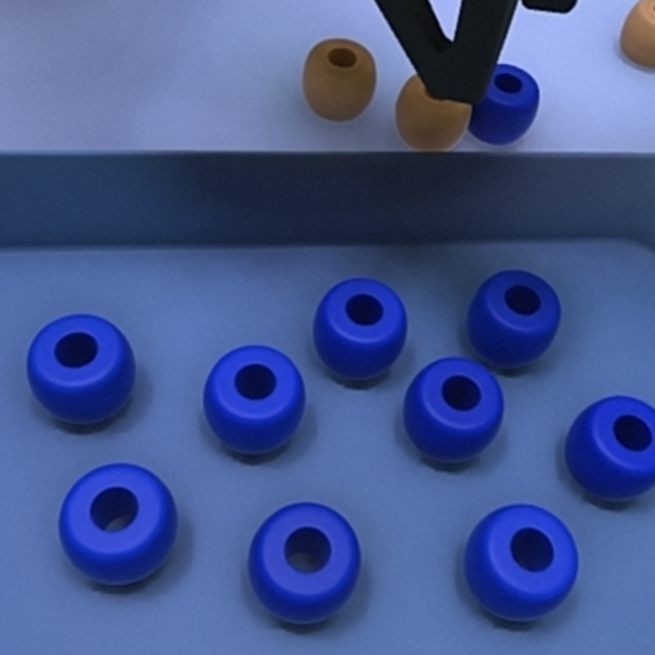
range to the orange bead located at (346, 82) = 28.6 centimeters.
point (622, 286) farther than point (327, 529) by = 7.8 centimeters.
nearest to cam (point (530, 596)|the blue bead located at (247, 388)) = Point (530, 596).
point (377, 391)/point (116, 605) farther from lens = Point (377, 391).
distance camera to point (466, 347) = 25.0 centimeters.
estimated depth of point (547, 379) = 24.6 centimeters.
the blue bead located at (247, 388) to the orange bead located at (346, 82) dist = 12.6 centimeters.
